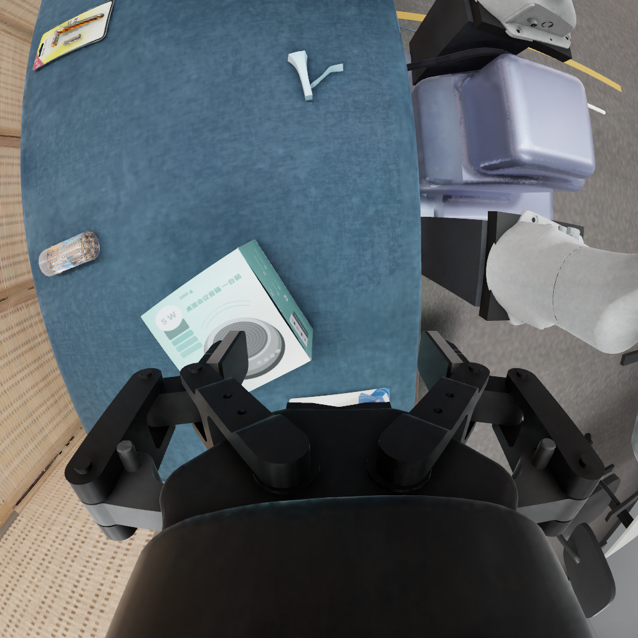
Which way should I jog the tool to line it up with the clear jar near (82, 250), left or right?
Options: right | left
-> left
Is it an upward or downward move in the gripper's image to point at the clear jar near (82, 250)?
Options: down | up
-> up
how much further does the gripper need to advance to be level with the clear jar near (82, 250)
Options: 60.6 cm | 37.8 cm | 14.7 cm | 23.6 cm
-> 23.6 cm
What about the spot at (608, 275), within 10 cm of the jaw tips?
Options: Yes | No
-> No
